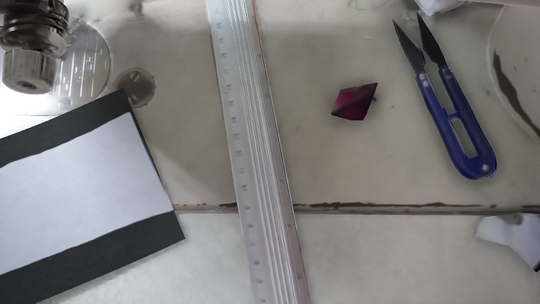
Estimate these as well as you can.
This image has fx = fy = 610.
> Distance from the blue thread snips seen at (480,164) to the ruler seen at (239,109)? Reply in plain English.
That's roughly 13.9 cm.
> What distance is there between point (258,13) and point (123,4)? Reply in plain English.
Best guess: 8.2 cm.
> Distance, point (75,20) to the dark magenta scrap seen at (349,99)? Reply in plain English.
About 17.0 cm, straight-line.
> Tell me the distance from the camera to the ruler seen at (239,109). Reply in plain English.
Roughly 34.7 cm.
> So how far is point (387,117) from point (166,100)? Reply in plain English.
It comes to 12.8 cm.
